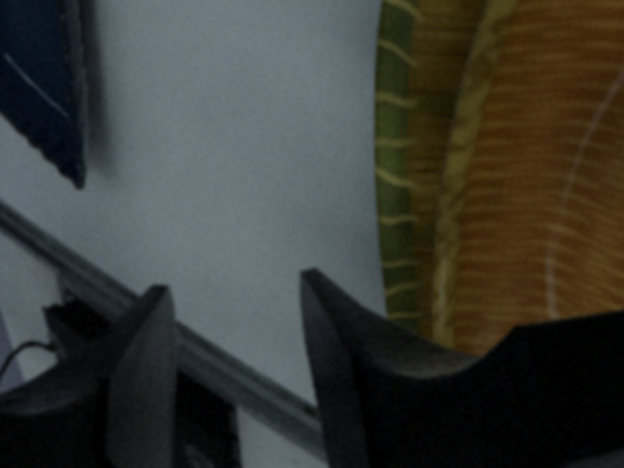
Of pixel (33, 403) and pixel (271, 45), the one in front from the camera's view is pixel (33, 403).
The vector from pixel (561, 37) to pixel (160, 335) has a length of 0.116 meters.
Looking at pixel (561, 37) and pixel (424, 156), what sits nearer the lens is pixel (561, 37).
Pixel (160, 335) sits 0.133 meters from the camera.
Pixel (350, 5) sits 0.209 meters from the camera.
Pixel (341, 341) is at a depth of 0.100 meters.
